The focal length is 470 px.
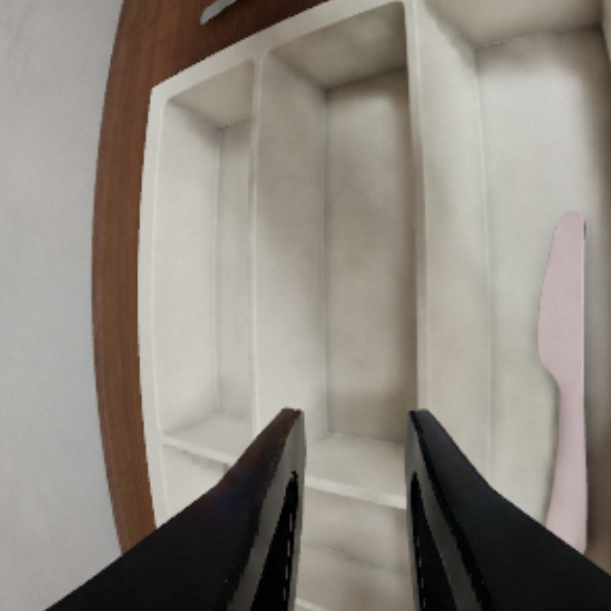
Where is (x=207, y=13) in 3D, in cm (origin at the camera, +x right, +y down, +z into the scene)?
(-9.8, -26.3, 37.2)

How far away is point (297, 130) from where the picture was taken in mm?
273

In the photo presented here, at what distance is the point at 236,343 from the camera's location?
33.4 cm

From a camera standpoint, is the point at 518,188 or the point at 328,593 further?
the point at 328,593

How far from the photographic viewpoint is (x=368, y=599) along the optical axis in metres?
0.230

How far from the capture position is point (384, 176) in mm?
257

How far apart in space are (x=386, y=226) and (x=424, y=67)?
0.091 m

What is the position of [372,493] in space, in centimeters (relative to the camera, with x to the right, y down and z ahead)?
(2.9, 8.8, 20.8)

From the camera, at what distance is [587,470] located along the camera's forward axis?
0.610ft

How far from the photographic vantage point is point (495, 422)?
217 millimetres

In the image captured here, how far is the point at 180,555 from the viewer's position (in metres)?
0.050

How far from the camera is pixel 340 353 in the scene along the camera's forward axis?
276 mm

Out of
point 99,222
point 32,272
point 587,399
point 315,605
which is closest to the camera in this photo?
point 587,399

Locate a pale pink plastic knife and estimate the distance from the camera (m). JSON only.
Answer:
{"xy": [566, 238], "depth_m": 0.192}

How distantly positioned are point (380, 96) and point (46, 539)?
0.516 metres

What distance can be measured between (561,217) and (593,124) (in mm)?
50

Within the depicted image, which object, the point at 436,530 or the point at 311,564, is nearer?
the point at 436,530

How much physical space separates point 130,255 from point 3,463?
0.250 meters
